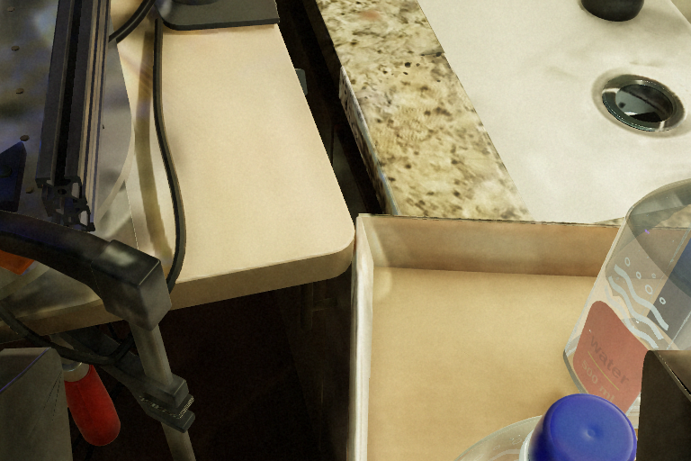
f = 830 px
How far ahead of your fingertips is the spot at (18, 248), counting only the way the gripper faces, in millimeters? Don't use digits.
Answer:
two hundred seventy millimetres
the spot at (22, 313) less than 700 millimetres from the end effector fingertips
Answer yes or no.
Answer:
yes
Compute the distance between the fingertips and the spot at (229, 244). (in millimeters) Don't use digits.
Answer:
three hundred thirty-three millimetres
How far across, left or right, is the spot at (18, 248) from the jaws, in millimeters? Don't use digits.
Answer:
left: one hundred seventy-one millimetres
